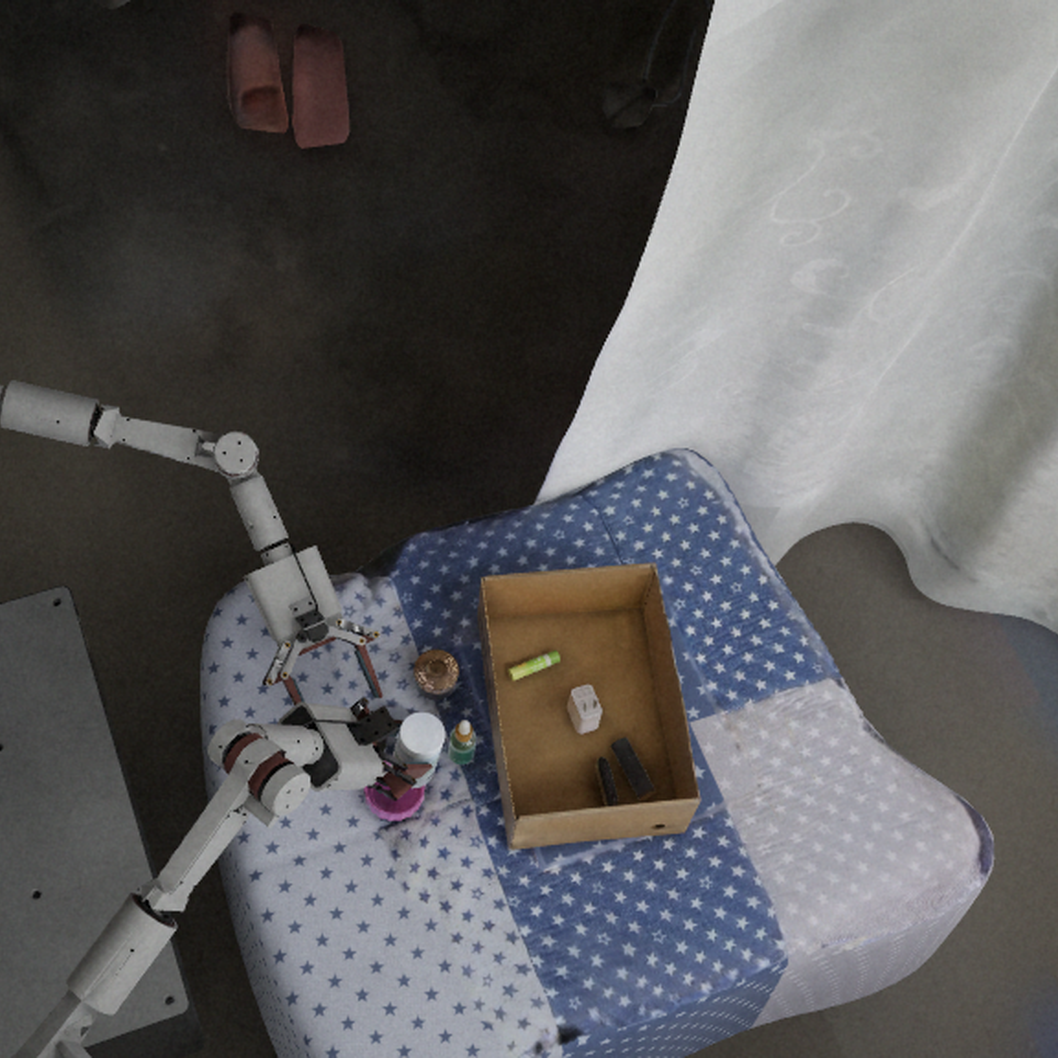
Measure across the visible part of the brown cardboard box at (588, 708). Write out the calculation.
True span ≈ 31.2 cm
Opposite edges: (570, 569), (606, 839)
Apparent span = √((606 − 570)² + (839 − 569)²) = 272 px
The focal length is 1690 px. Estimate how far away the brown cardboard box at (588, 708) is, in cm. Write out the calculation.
Depth = focal length × true span / apparent span = 1690 × 31.2 / 272 = 193.9 cm
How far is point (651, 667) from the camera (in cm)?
201.6
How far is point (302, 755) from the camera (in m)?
1.623
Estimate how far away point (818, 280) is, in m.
1.771
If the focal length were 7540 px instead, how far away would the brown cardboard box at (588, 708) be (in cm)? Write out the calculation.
Depth = focal length × true span / apparent span = 7540 × 31.2 / 272 = 864.9 cm
